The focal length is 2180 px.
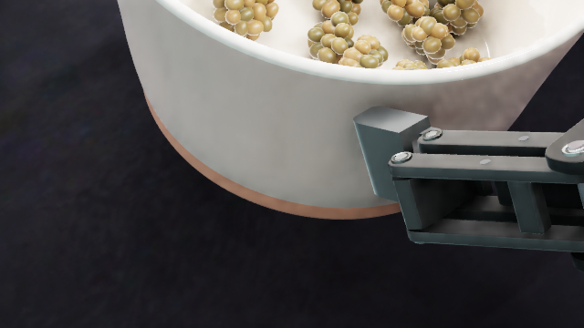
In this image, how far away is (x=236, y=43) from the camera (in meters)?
0.467

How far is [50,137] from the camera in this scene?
0.622 m

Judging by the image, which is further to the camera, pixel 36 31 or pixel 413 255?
pixel 36 31

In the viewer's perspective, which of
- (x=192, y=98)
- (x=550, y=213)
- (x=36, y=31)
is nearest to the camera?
(x=550, y=213)

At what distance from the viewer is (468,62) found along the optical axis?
545mm

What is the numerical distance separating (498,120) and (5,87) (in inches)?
7.09

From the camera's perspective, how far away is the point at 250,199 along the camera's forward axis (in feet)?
1.743

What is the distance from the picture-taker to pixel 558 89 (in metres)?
0.624

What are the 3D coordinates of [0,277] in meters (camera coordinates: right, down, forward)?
(-0.080, 0.031, 0.599)

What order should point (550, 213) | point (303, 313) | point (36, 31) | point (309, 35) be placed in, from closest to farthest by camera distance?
point (550, 213)
point (309, 35)
point (303, 313)
point (36, 31)

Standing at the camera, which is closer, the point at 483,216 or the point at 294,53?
the point at 483,216

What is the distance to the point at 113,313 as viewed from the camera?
592 millimetres

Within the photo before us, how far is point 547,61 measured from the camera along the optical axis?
48.8cm

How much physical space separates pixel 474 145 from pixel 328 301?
15.7 cm

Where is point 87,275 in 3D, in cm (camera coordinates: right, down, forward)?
(-5.6, 3.1, 59.8)

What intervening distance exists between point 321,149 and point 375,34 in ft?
0.243

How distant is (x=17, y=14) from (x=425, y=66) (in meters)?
0.155

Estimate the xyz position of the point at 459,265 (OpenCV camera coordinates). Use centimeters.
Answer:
(4.6, 2.8, 59.5)

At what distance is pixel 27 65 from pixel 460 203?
217 mm

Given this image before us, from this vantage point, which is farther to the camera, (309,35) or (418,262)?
(418,262)

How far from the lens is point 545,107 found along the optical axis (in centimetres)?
62.1

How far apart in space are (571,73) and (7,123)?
163 mm

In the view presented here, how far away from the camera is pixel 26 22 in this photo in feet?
2.112
